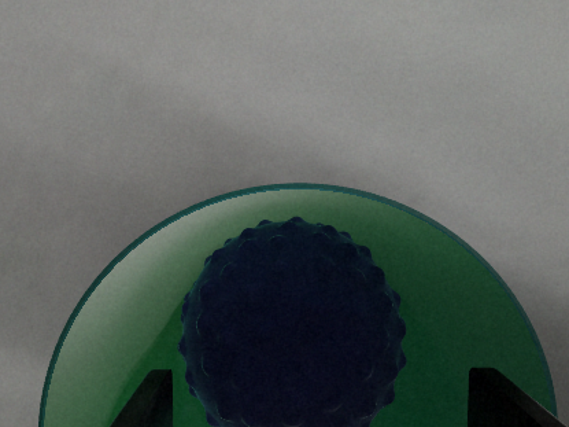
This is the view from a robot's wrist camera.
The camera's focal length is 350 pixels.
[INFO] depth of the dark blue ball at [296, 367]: 97 mm
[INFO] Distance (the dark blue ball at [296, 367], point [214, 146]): 119 mm
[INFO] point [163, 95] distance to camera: 175 mm
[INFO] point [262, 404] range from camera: 100 mm
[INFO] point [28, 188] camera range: 177 mm
